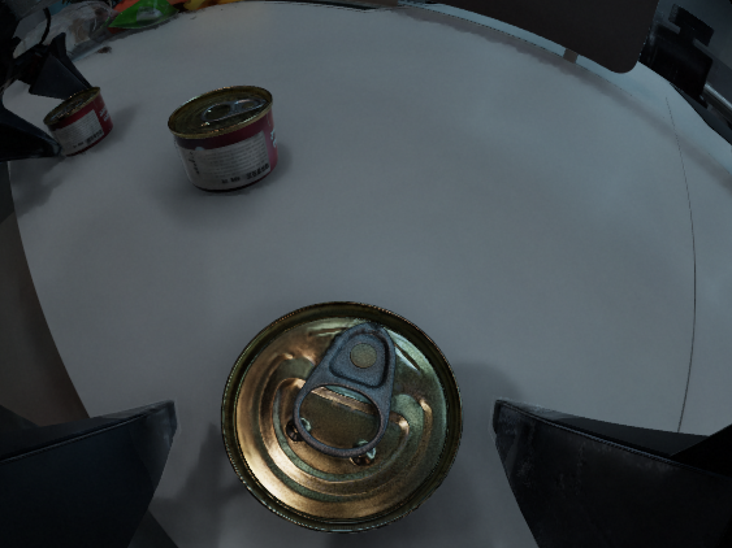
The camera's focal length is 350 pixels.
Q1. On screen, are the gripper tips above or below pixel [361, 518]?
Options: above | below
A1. above

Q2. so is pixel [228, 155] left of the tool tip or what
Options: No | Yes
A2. Yes

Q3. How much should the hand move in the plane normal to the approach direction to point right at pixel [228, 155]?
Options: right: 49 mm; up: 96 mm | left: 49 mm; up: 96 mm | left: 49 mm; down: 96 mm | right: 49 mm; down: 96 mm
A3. left: 49 mm; up: 96 mm

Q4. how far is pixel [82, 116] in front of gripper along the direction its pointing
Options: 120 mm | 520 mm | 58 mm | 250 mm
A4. 120 mm

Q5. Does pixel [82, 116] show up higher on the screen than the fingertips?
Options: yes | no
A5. yes

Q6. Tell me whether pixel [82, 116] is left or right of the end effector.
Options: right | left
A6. left

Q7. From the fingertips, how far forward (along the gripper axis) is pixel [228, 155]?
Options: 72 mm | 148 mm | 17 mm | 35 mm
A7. 72 mm

